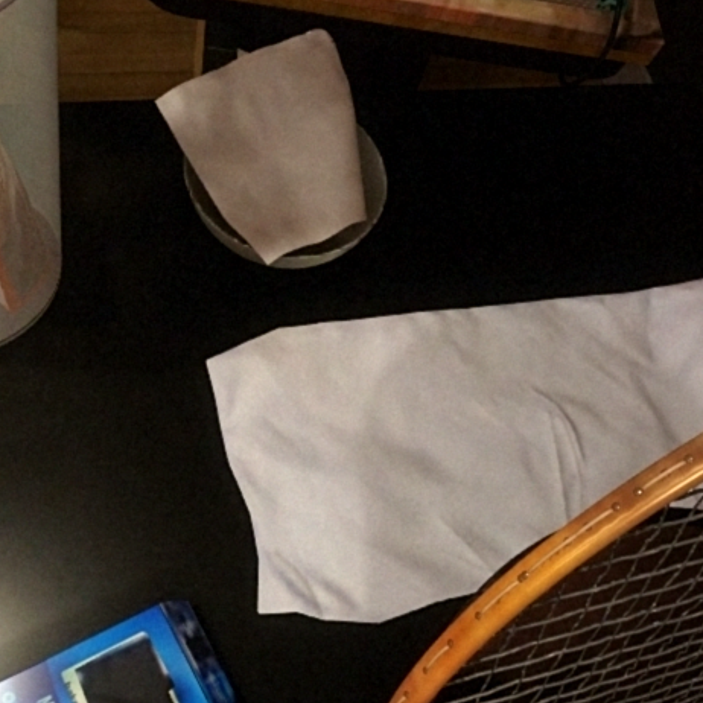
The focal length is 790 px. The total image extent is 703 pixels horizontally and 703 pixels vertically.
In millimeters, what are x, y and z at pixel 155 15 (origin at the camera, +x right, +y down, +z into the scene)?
(-431, -737, 1765)

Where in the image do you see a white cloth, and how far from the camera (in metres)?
(271, 162), 0.634 metres

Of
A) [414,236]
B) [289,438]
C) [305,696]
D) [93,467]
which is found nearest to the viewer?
[305,696]

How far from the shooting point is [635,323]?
2.378 feet

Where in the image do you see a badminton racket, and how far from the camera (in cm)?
(612, 516), 14.6 cm

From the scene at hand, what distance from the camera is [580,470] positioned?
649mm

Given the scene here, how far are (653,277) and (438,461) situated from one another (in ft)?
0.986

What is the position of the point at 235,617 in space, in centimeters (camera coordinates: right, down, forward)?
(-8.1, 18.5, 54.1)

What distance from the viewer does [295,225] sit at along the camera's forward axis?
0.620 meters

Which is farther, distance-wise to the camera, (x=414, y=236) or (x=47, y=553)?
(x=414, y=236)

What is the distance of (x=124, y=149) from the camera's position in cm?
68.7

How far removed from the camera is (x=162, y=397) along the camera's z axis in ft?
1.961

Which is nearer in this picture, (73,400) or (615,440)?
(73,400)

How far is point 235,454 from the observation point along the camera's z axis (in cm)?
57.7

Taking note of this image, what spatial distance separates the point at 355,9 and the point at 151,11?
1067 mm

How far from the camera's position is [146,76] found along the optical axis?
66.41 inches

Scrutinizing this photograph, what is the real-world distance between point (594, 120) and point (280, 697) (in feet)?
2.095

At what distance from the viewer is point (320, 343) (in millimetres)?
643
